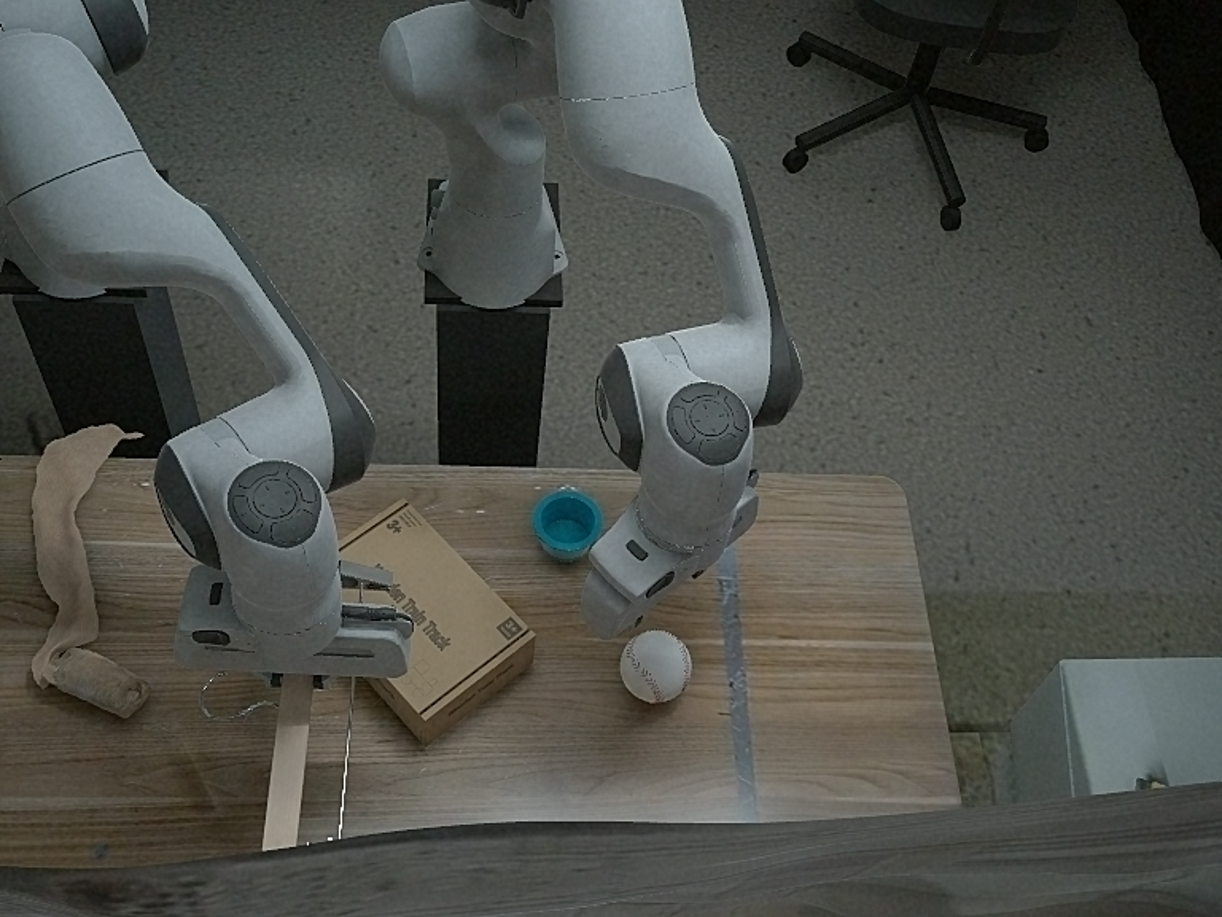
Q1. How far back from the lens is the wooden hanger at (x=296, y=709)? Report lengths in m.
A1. 1.24 m

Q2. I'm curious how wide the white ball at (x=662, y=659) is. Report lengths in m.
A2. 0.07 m

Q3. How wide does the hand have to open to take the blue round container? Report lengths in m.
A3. 0.07 m

